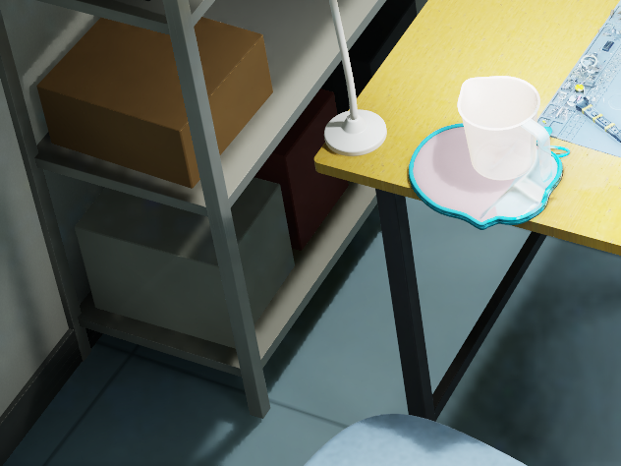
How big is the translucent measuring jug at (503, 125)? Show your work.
True size ≈ 16.1 cm
Opposite edges: (492, 76), (516, 177)
Size in the image = √((516 - 492)² + (177 - 76)²) = 104 px
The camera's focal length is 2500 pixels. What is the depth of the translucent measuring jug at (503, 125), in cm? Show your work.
Distance = focal length · true size / size in the image = 2500 · 16.1 / 104 = 387.0 cm
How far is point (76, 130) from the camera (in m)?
4.471
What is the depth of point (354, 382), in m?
4.760
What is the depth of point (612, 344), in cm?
478.6
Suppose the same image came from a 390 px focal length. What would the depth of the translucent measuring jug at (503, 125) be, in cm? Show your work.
Distance = focal length · true size / size in the image = 390 · 16.1 / 104 = 60.4 cm
